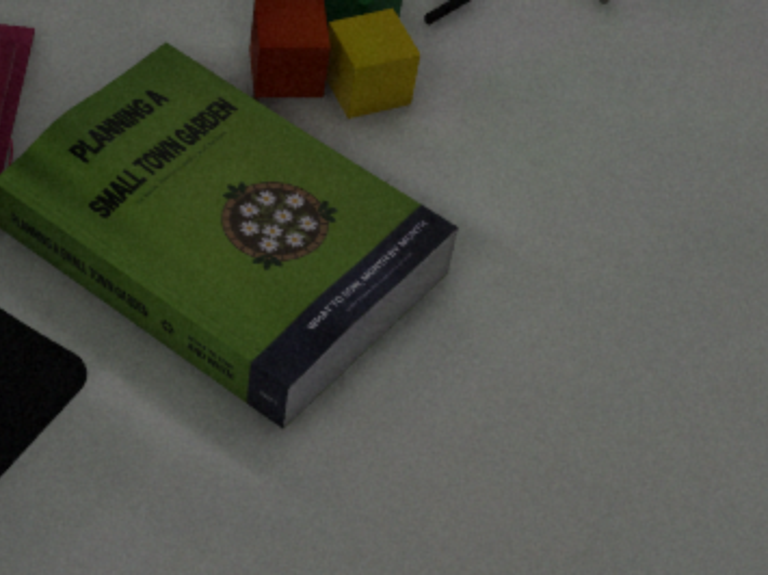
Can you estimate how long the green book at pixel 286,217 is?
Answer:
Approx. 0.26 m.
Say the depth of the green book at pixel 286,217.
Answer:
Approx. 1.36 m.
